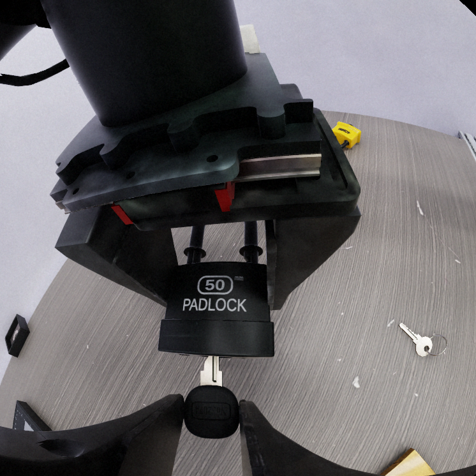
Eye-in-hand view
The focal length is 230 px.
Measure the gap from the fingertips to the black padlock at 238,314.
=> 0.041 metres
Measure the gap from the fingertips to the silver key at 422,342.
=> 0.196 metres
